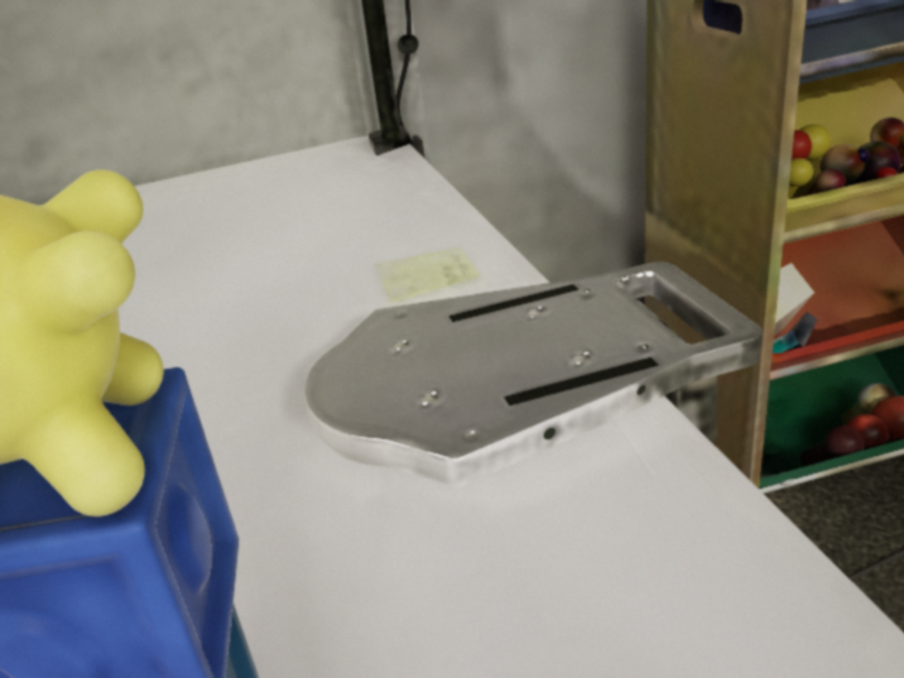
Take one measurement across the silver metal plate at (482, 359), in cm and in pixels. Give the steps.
True size ≈ 27.9 cm
Edges: (309, 414), (761, 341)
Size in the image = √((761 − 309)² + (414 − 341)²) = 458 px
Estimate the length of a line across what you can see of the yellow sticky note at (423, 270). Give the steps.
True size ≈ 7.7 cm
Edges: (382, 283), (467, 258)
Size in the image = √((467 − 382)² + (283 − 258)²) = 89 px
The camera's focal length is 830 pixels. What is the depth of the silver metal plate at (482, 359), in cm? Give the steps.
Depth = focal length × true size / size in the image = 830 × 27.9 / 458 = 50.6 cm
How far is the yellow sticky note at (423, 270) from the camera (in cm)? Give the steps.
Depth = focal length × true size / size in the image = 830 × 7.7 / 89 = 71.8 cm
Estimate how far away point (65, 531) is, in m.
0.14
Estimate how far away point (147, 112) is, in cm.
101.6
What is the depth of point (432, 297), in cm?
66.0
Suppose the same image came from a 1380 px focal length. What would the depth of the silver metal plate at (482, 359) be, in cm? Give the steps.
Depth = focal length × true size / size in the image = 1380 × 27.9 / 458 = 84.1 cm
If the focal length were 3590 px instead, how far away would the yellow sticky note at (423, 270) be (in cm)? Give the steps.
Depth = focal length × true size / size in the image = 3590 × 7.7 / 89 = 310.6 cm
